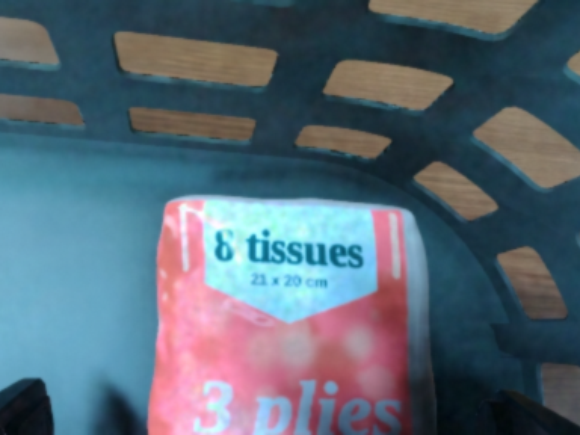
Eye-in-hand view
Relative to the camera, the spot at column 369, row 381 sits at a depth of 98 mm.
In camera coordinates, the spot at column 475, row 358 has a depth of 131 mm.
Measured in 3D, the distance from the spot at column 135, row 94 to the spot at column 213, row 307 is 43 mm.
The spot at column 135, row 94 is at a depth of 90 mm.
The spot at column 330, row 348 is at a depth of 98 mm.
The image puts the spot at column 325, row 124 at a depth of 101 mm.
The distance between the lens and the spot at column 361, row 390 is 98 mm.
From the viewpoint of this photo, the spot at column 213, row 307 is 97 mm away.
